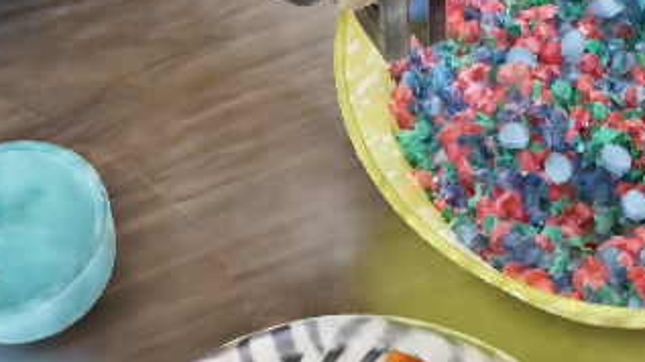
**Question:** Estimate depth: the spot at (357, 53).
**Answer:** Approximately 52.0 cm.

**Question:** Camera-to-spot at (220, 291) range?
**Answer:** 55.2 cm, roughly.

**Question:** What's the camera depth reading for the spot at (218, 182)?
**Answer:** Around 57.2 cm.

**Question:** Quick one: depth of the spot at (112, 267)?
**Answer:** The spot at (112, 267) sits about 55.9 cm away.

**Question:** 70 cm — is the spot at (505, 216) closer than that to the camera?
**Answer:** Yes.

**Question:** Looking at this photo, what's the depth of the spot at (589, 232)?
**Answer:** That's 53.6 cm.

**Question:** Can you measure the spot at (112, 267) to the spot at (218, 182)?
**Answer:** I get 4.3 cm.

